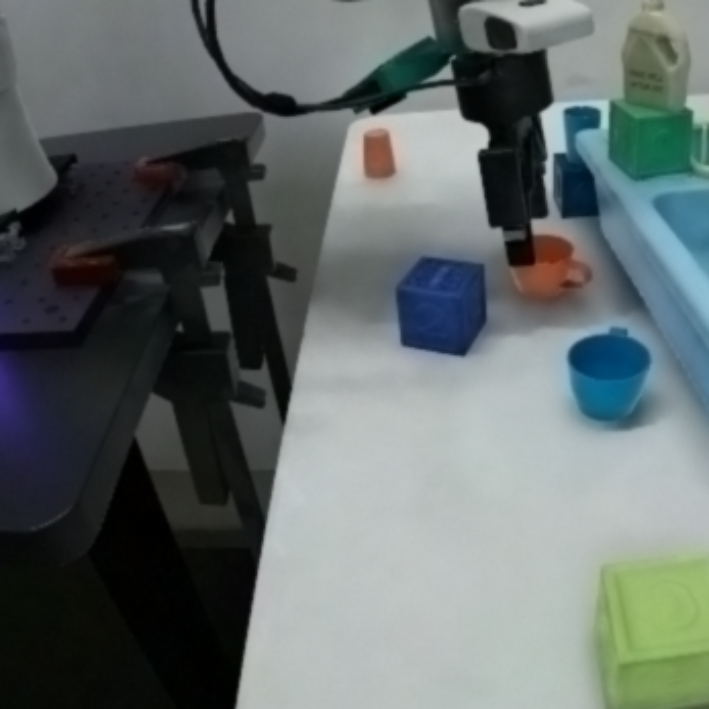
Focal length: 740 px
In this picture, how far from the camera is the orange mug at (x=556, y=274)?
Roughly 592 millimetres
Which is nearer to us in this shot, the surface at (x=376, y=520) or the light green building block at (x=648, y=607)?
The light green building block at (x=648, y=607)
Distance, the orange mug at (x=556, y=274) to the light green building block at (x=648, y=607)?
Roughly 351 millimetres
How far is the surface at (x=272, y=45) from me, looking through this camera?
Roughly 1063 millimetres
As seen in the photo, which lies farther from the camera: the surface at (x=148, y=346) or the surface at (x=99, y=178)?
The surface at (x=99, y=178)
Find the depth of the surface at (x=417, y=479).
Roughly 458 millimetres
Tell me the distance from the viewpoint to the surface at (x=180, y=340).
Roughly 486 millimetres
